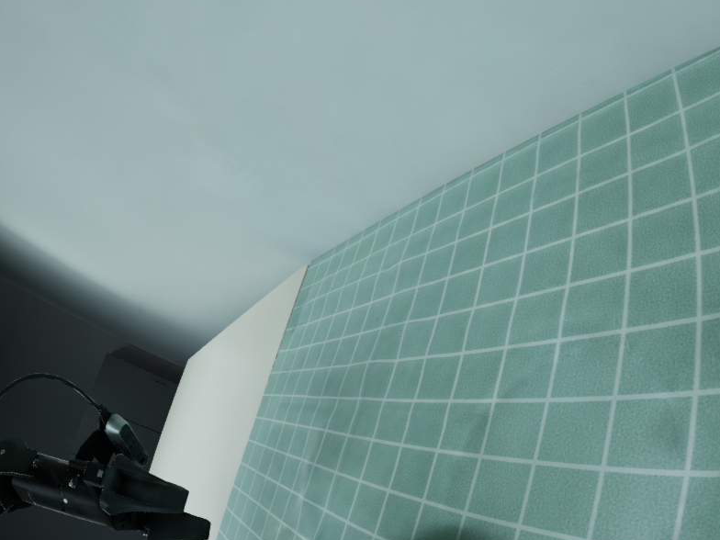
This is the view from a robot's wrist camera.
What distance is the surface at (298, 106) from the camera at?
0.47 meters

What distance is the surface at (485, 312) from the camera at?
0.35 meters

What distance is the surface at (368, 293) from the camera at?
0.56 meters

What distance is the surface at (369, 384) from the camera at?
0.45 meters

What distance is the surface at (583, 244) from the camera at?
0.29 meters

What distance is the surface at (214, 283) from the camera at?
1.18 meters

